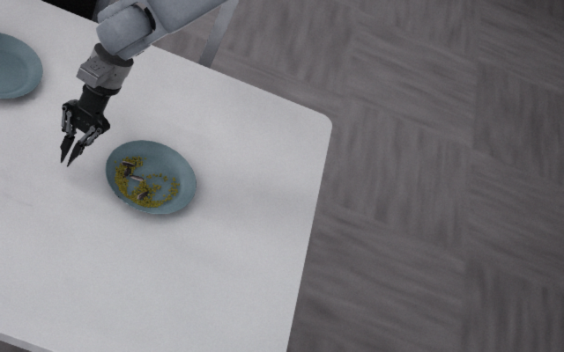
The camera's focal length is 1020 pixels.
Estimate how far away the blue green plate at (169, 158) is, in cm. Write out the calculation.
Actual span ≈ 18.3 cm
Opposite edges: (109, 156), (192, 198)
Apparent span = sqrt((192 - 109)^2 + (198 - 156)^2) = 93 px
Depth = focal length * actual span / apparent span = 1020 * 18.3 / 93 = 200.7 cm
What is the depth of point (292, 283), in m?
1.993
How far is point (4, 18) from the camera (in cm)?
216.3
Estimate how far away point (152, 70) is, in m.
2.223
